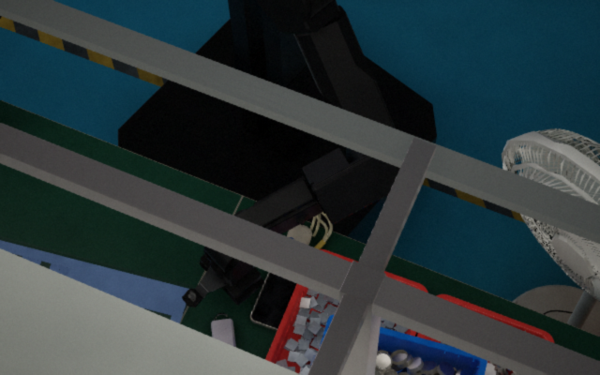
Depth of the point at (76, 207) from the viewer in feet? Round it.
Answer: 8 feet
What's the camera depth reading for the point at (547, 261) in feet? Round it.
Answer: 10 feet
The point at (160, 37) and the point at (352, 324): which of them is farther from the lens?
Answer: The point at (160, 37)
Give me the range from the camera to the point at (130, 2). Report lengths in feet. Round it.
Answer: 12 feet
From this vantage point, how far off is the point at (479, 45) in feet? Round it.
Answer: 11 feet
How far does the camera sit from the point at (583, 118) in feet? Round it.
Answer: 11 feet
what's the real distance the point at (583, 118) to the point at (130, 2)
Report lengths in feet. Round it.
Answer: 4 feet
